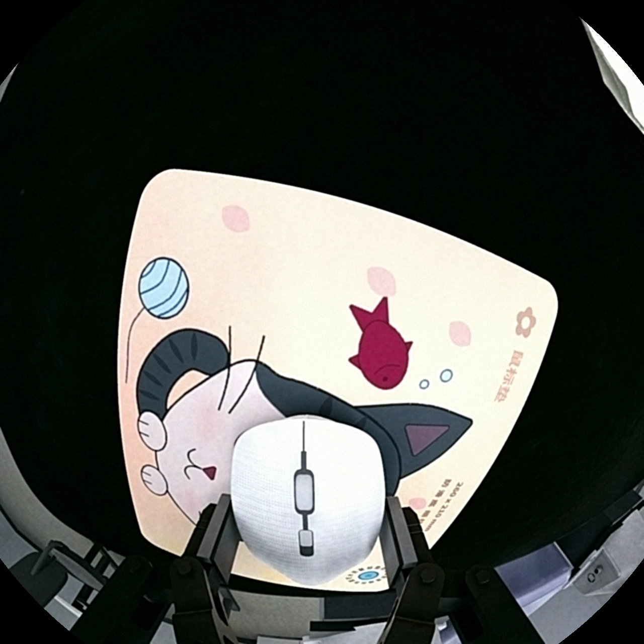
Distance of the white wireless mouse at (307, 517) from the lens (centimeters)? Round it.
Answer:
Depth: 8 centimeters.
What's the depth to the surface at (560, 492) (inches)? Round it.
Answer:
Approximately 5 inches.
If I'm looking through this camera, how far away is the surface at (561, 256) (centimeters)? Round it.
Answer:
That's 10 centimeters.
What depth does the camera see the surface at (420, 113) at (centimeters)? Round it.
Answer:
9 centimeters from the camera.
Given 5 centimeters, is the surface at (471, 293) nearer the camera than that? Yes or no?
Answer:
No
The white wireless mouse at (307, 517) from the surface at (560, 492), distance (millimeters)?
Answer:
I get 226 millimeters.
